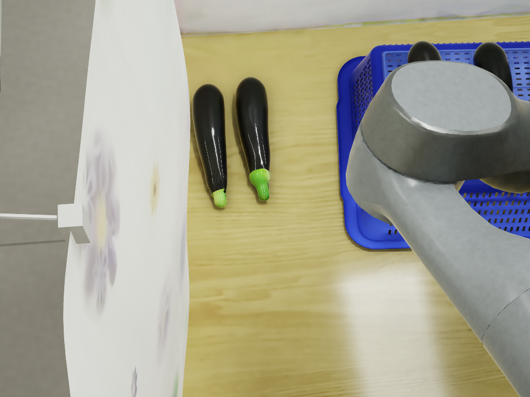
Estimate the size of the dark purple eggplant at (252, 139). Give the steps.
Actual size ≈ 14.5 cm
Edges: (250, 77), (255, 187)
Apparent size = sqrt((255 - 250)^2 + (187 - 77)^2) = 110 px
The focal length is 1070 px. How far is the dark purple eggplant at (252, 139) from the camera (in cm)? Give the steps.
Depth = focal length * actual size / apparent size = 1070 * 14.5 / 110 = 141.0 cm
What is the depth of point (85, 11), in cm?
229.8
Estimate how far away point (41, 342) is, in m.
2.035
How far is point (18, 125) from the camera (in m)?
2.200
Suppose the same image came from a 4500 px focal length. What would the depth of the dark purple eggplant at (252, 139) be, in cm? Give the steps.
Depth = focal length * actual size / apparent size = 4500 * 14.5 / 110 = 593.2 cm
